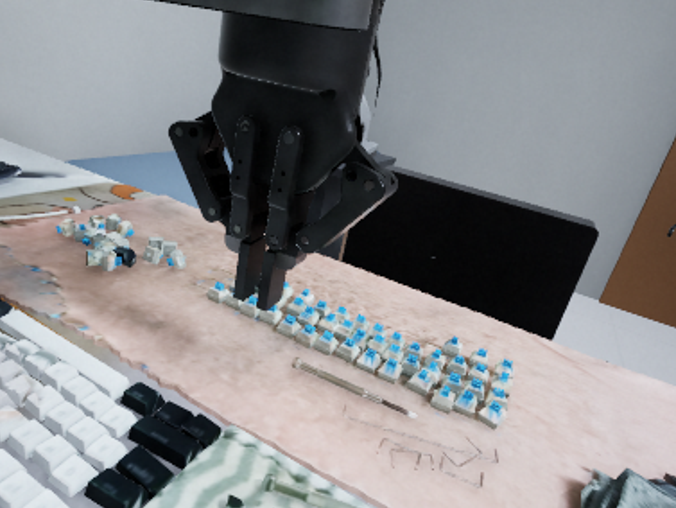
How far is the spot at pixel 357,374 away from the spot at pixel 277,480? Measure in mm. Reply in plain English.
About 124mm apart.

Is the spot at pixel 185,196 set back farther from the camera than the spot at pixel 357,374?
yes

Which object, the spot at pixel 133,307 or the spot at pixel 277,480, has more distance to the camera? Reply in plain English.
The spot at pixel 133,307 sits farther back.

distance camera the spot at pixel 208,279
Measure in mm. Reply in plain English.
436mm.

Compute the depth of the spot at pixel 452,325 in camera coordinates. Measure in mm. Reply in plain English.
About 452mm from the camera.

Say the depth of the spot at pixel 223,131. Measure in mm. Reply in plain English.
The spot at pixel 223,131 sits about 248mm away.

